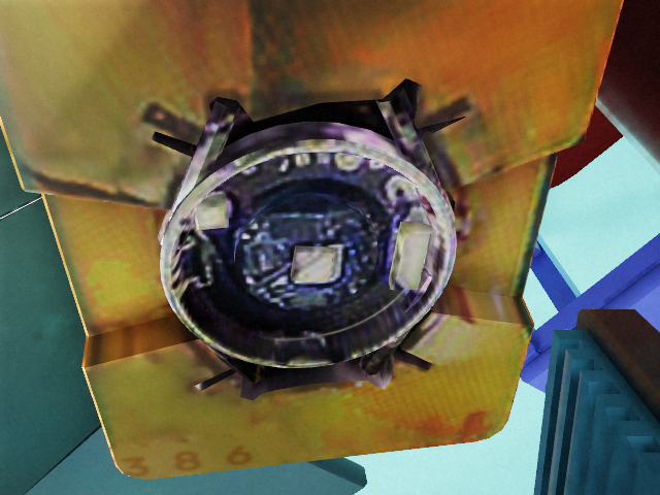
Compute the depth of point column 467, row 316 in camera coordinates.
110 millimeters
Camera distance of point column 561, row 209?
1076 millimeters
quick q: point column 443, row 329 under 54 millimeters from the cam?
no
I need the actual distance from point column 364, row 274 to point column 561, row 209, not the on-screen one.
1039 millimeters
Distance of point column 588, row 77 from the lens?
85 millimeters
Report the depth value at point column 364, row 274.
102 millimeters
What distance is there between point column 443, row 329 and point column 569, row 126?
38 millimeters
